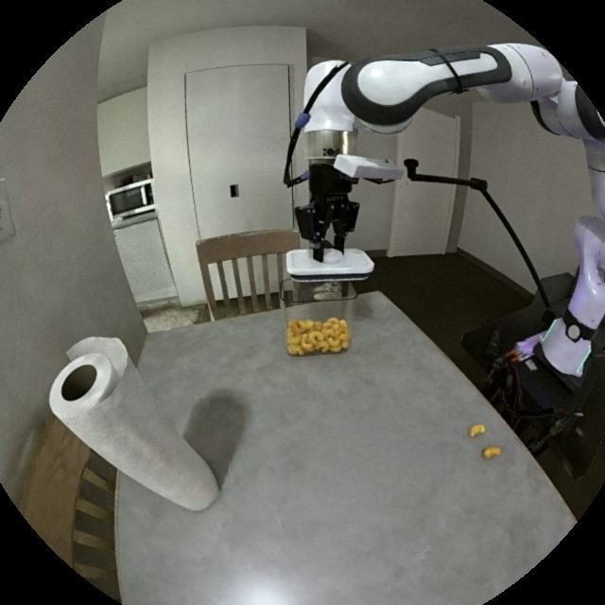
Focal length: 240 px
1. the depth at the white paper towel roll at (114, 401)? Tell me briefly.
Somewhere near 12.8 cm.
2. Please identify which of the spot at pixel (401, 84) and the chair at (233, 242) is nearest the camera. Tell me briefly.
The spot at pixel (401, 84), I think.
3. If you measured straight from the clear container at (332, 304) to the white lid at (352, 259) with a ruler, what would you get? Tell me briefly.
Approximately 9.5 cm.
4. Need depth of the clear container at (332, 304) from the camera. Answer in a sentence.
The camera is 46.7 cm from the clear container at (332, 304).
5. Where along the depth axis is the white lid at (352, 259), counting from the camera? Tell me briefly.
Approximately 44.9 cm.
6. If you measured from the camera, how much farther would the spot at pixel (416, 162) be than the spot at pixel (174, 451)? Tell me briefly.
30.5 cm behind.
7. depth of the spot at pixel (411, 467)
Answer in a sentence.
That's 30.8 cm.
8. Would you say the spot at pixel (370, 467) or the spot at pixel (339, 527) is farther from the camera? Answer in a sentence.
My answer is the spot at pixel (370, 467).
